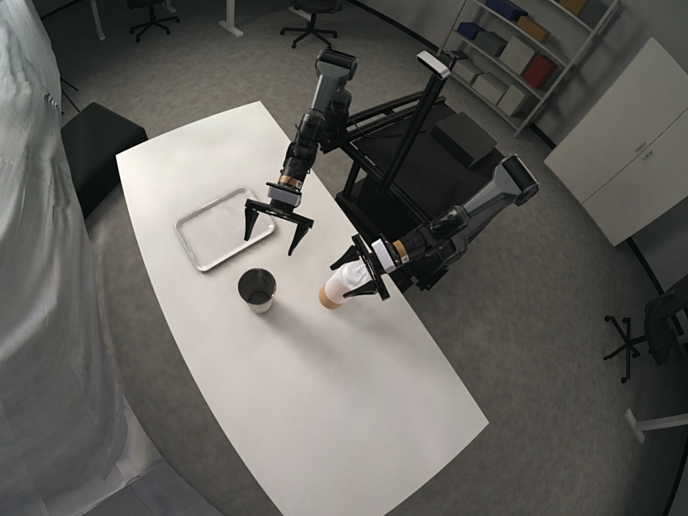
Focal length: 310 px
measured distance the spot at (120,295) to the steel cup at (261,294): 1.141 m
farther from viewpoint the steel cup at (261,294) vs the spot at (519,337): The spot at (519,337)
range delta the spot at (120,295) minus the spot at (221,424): 0.731 m
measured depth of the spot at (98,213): 1.510 m
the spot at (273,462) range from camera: 0.617 m
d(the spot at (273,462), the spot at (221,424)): 0.152 m
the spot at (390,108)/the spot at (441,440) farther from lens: The spot at (390,108)
